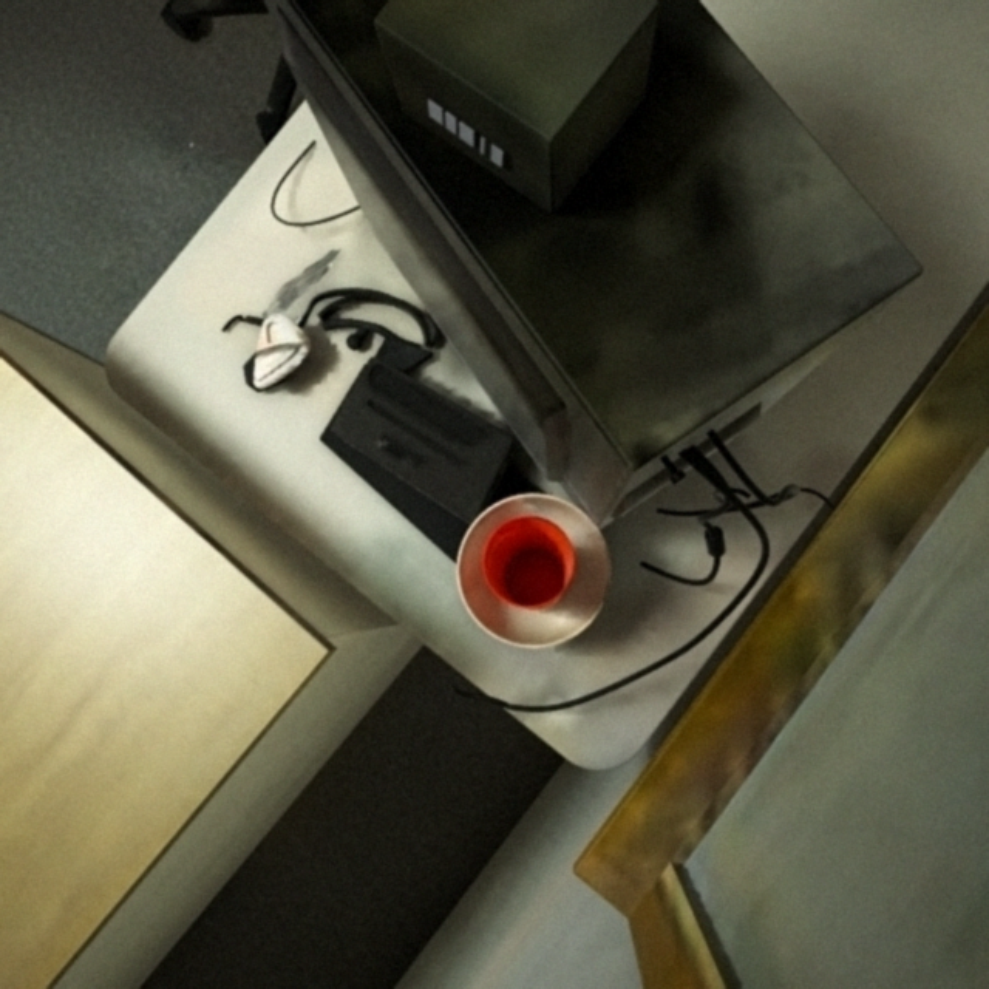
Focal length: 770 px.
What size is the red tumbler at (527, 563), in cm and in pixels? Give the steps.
Real span ~ 8.5 cm
Edges: (508, 603), (549, 520)
Span in pixels = sqrt((549 - 508)**2 + (603 - 520)**2) = 93 px
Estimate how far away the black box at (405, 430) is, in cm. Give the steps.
Real span ~ 18.5 cm
Edges: (347, 396), (498, 484)
Span in pixels = sqrt((498 - 347)**2 + (484 - 396)**2) = 175 px
Distance from the camera = focal length * real span / span in pixels = 770 * 18.5 / 175 = 81.4 cm
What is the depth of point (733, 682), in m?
0.591
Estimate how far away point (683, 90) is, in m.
0.437
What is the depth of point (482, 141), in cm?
40.2
